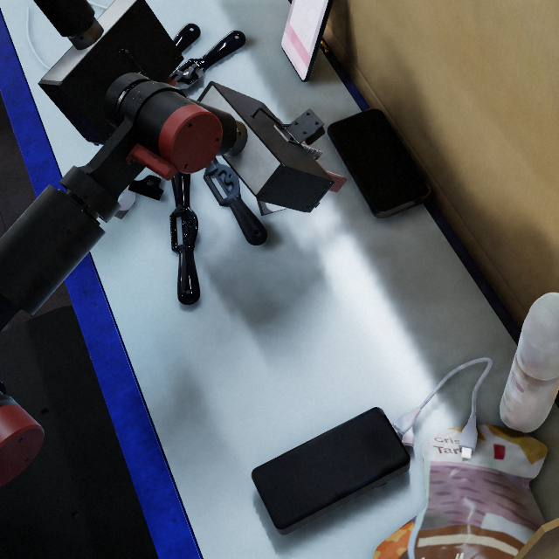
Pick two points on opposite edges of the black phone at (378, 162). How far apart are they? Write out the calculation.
Actual size: about 7.7 cm
Edge pixels: (352, 178), (405, 147)
Apparent size = sqrt((405 - 352)^2 + (178 - 147)^2) = 61 px
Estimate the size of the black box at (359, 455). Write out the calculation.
Actual size: about 16.4 cm
Edge pixels: (264, 504), (413, 428)
Apparent size = sqrt((413 - 264)^2 + (504 - 428)^2) = 167 px
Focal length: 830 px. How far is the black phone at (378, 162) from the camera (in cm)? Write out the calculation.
Distance = focal length * actual size / apparent size = 830 * 7.7 / 61 = 104.8 cm
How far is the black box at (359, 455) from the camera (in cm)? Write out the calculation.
Distance = focal length * actual size / apparent size = 830 * 16.4 / 167 = 81.5 cm
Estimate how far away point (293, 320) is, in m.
0.923
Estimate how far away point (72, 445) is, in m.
1.352
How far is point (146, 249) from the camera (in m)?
0.994
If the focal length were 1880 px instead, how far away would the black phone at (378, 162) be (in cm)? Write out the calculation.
Distance = focal length * actual size / apparent size = 1880 * 7.7 / 61 = 237.3 cm
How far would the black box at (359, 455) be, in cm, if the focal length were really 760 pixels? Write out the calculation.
Distance = focal length * actual size / apparent size = 760 * 16.4 / 167 = 74.6 cm
